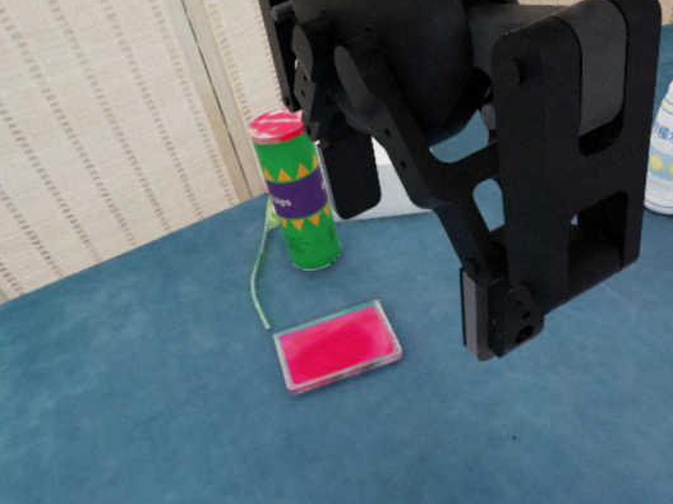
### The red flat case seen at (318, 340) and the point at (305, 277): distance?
The distance is about 121 mm.

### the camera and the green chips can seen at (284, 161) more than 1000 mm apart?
No

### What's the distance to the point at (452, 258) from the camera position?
Its depth is about 640 mm.

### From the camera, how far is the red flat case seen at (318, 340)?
That's 568 mm.

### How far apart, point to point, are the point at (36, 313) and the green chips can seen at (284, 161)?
It's about 459 mm.

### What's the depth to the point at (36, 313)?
Approximately 721 mm.

